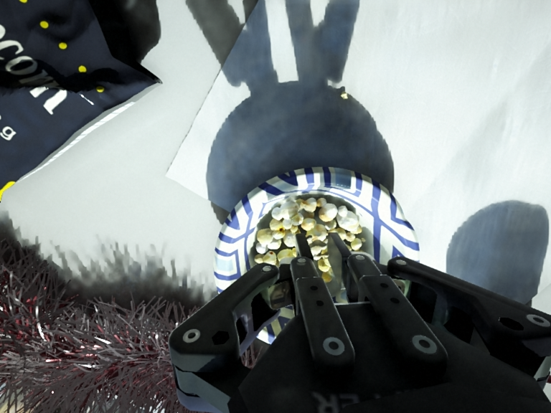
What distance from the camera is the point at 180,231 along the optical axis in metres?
0.203

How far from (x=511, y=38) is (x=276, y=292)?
228 mm

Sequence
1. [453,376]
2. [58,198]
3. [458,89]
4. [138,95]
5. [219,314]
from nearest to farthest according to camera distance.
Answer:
[453,376] < [219,314] < [138,95] < [458,89] < [58,198]

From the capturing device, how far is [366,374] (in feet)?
0.218

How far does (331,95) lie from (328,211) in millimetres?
85

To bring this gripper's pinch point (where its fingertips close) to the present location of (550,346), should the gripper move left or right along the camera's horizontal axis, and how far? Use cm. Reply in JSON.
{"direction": "right", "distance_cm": 5.7}

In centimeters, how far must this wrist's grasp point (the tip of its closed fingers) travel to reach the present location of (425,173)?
10.6

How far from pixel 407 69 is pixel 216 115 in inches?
5.47

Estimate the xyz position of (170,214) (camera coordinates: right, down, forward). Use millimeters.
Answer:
(-87, 7, 198)

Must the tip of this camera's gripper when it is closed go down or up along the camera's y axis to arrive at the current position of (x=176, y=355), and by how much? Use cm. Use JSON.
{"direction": "down", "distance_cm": 2.0}

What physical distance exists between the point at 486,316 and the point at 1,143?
0.251m

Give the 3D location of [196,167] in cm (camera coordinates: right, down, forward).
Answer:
(-6.1, -3.0, 18.7)

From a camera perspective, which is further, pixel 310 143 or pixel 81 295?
pixel 81 295

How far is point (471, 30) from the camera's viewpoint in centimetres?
16.1

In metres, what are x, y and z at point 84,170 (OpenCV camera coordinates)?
(-0.149, -0.028, 0.187)

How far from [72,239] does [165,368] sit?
133mm

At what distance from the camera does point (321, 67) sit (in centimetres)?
16.8

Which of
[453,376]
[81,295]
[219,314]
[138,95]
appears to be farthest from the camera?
[81,295]

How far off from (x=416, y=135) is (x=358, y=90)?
5.6cm

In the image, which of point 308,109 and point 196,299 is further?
point 196,299

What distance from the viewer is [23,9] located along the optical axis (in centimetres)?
12.1

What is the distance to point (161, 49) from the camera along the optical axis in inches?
6.50

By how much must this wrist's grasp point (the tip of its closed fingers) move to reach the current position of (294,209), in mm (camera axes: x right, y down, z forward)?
(-15, -26, 6)

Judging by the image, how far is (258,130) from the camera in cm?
17.9

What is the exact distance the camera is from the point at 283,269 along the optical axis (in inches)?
5.01

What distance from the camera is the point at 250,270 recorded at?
0.118 m

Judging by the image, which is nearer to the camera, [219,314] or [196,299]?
[219,314]
